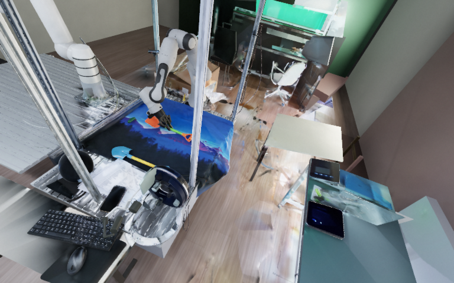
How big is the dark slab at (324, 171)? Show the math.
Physical size ≈ 24.3 cm
Edge pixels: (309, 168), (339, 174)
Size in the image = √((339 − 309)² + (174 − 168)²) = 31 px
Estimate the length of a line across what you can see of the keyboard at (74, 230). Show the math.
Physical size ≈ 13.7 cm
Edge pixels: (72, 243), (78, 214)
Size in the image = √((78 − 72)² + (243 − 214)²) = 30 px
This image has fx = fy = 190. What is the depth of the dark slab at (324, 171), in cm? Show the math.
Depth = focal length × physical size ÷ size in the image = 190 × 24.3 ÷ 31 = 148.9 cm
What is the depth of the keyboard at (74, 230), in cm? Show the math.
Depth = focal length × physical size ÷ size in the image = 190 × 13.7 ÷ 30 = 86.8 cm
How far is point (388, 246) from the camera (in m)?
1.154
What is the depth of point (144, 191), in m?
0.887
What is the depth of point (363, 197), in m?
1.396
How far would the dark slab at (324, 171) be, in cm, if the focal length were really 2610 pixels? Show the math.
Depth = focal length × physical size ÷ size in the image = 2610 × 24.3 ÷ 31 = 2045.9 cm
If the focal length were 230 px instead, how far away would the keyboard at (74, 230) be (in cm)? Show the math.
Depth = focal length × physical size ÷ size in the image = 230 × 13.7 ÷ 30 = 105.0 cm
